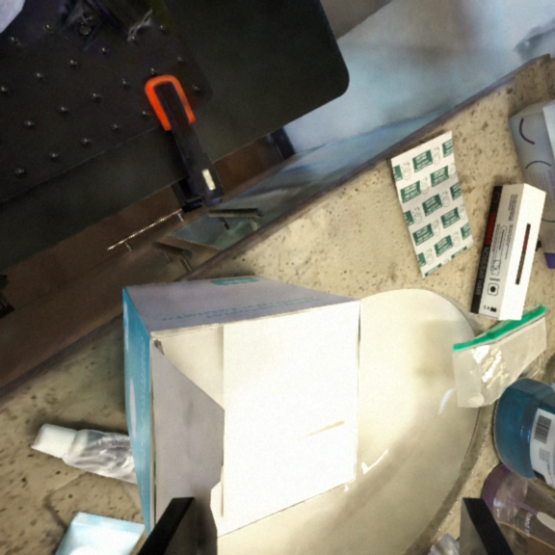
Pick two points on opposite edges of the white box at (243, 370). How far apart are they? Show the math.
Actual span ≈ 15.9 cm
Endpoints: (241, 276), (247, 526)
Span in the image = sqrt((247 - 241)^2 + (526 - 276)^2) = 250 px
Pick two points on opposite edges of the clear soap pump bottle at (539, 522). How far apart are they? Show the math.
Actual span ≈ 5.6 cm
Endpoints: (531, 537), (554, 498)
Span in the image = sqrt((554 - 531)^2 + (537 - 498)^2) = 45 px
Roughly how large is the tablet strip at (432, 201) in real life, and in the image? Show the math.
Actual span ≈ 13.3 cm
Endpoints: (421, 144), (444, 263)
Span in the image = sqrt((444 - 421)^2 + (263 - 144)^2) = 121 px
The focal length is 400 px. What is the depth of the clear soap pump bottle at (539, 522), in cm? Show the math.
Depth = focal length * actual span / span in the image = 400 * 5.6 / 45 = 49.8 cm
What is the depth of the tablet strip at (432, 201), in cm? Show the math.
Depth = focal length * actual span / span in the image = 400 * 13.3 / 121 = 44.0 cm
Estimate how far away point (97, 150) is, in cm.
32.3
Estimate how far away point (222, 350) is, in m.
0.178
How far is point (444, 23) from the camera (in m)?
0.597
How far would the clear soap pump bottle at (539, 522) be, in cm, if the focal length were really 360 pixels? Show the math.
Depth = focal length * actual span / span in the image = 360 * 5.6 / 45 = 44.8 cm
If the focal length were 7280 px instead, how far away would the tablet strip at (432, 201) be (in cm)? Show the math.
Depth = focal length * actual span / span in the image = 7280 * 13.3 / 121 = 800.2 cm
